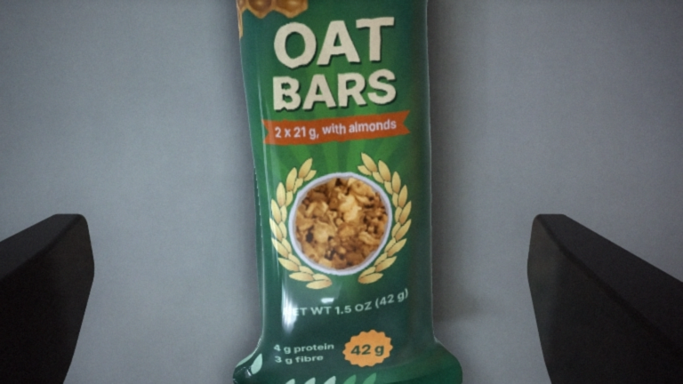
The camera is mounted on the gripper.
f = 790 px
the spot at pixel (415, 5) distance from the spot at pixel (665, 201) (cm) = 9
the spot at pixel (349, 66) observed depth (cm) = 16
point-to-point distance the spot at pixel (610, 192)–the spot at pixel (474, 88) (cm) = 5
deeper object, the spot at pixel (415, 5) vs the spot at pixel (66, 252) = spot at pixel (415, 5)
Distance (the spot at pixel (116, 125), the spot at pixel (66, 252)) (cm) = 9
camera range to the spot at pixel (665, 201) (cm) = 21
